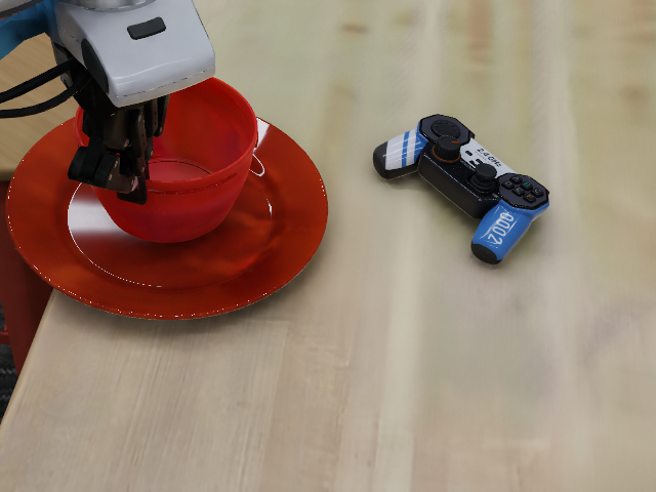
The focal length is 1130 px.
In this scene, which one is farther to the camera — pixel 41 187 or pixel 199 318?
pixel 41 187

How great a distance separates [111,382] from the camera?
0.819 metres

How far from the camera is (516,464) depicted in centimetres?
80.3

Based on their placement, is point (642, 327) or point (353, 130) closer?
point (642, 327)

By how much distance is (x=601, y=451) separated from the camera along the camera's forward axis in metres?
0.818

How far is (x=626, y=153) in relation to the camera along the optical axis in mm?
1058

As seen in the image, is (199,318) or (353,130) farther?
(353,130)

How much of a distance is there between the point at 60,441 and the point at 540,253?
0.422 m

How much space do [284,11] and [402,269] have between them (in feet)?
1.207

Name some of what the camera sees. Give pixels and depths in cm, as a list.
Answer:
- game controller (423,148): 97.8 cm

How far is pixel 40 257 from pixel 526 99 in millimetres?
497

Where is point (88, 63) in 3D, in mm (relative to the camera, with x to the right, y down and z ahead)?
(-137, -105, 648)

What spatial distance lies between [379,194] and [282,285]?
162 mm

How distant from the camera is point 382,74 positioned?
110.7cm

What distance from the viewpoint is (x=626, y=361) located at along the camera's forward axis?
34.66 inches

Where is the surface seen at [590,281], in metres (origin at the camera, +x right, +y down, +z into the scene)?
(0.217, 0.029, 0.937)

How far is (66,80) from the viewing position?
0.713 meters

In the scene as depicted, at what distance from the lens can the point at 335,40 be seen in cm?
113.8
